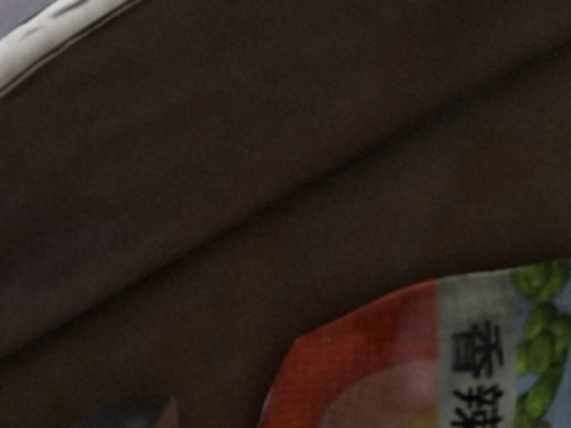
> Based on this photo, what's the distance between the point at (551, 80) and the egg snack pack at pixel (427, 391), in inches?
1.8
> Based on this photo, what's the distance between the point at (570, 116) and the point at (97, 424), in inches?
2.9
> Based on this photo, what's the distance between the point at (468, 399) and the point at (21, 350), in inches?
2.2
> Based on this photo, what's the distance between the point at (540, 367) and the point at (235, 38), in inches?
2.0
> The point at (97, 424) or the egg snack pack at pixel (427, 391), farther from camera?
egg snack pack at pixel (427, 391)
